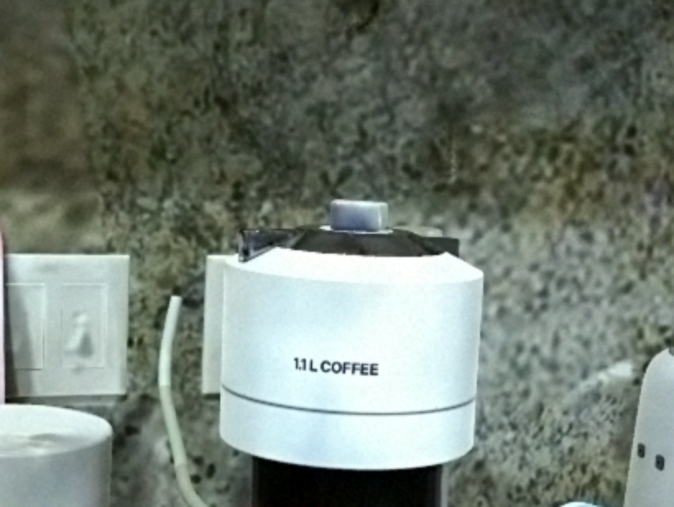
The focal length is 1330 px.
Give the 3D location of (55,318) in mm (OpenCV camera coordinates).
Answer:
(-218, 50, 1031)

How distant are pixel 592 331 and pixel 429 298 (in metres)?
0.555

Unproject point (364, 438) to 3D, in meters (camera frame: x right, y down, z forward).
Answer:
(0.013, 0.092, 0.657)

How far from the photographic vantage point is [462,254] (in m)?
1.137

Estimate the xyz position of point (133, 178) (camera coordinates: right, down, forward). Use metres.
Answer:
(-0.159, -0.058, 1.046)

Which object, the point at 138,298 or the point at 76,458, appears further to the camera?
the point at 138,298

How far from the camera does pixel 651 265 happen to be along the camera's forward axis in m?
1.194

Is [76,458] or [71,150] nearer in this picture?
[76,458]

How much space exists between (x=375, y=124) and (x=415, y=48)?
7.1 centimetres

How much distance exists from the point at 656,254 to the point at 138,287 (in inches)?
18.34

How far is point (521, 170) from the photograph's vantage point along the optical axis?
1146 mm

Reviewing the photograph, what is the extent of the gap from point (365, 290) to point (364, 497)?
11.8 cm

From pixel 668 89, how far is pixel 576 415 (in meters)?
0.301

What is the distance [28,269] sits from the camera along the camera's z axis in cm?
102.1

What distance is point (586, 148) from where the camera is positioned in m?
1.162

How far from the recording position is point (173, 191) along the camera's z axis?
1.056 metres

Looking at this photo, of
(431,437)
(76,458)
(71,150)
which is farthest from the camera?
(71,150)

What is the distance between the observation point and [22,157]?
101.9 centimetres

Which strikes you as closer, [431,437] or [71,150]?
[431,437]

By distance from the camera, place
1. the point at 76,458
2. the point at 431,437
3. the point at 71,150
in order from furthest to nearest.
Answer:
the point at 71,150 > the point at 76,458 > the point at 431,437

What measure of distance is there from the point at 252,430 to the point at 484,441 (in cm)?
52.0

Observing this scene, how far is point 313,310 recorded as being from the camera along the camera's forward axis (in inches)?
25.71

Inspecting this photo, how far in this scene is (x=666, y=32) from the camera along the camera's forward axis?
1.174 meters
